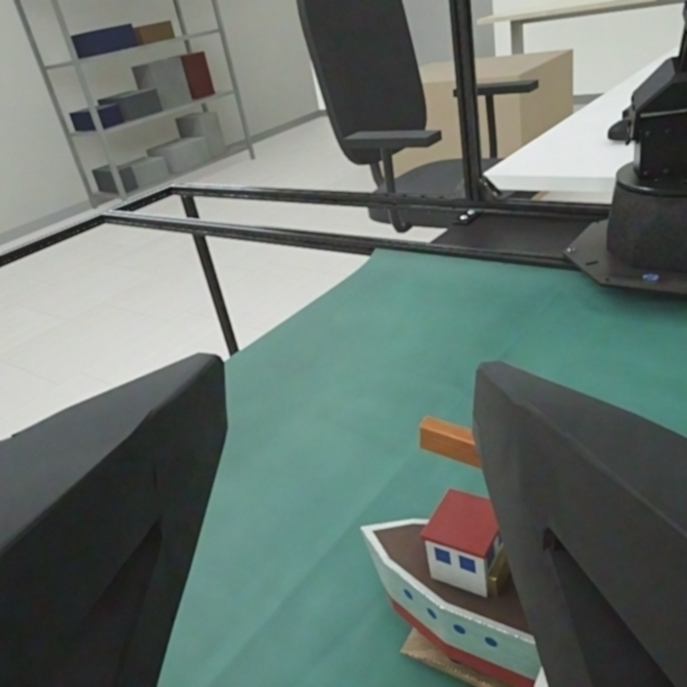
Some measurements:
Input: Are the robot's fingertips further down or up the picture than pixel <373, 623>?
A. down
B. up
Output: B
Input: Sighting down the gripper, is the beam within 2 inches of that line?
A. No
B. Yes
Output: A
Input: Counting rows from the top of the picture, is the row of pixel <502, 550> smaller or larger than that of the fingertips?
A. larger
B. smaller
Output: A
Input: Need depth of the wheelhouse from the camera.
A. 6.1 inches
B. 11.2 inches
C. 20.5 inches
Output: B
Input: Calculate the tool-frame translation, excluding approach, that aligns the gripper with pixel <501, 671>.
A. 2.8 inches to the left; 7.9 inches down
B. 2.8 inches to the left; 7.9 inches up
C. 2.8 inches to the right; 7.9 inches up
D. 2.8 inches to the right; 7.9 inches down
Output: D
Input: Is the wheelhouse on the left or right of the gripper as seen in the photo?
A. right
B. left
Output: A
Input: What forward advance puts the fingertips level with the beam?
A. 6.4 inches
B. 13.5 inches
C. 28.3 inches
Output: A
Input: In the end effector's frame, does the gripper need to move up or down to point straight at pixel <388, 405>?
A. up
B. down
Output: B
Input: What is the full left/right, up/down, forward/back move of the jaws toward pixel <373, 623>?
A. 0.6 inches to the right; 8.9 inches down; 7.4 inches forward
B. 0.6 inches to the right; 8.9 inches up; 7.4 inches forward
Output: A
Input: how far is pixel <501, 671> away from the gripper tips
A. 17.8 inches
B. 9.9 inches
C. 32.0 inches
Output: B
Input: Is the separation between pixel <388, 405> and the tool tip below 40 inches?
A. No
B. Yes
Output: B
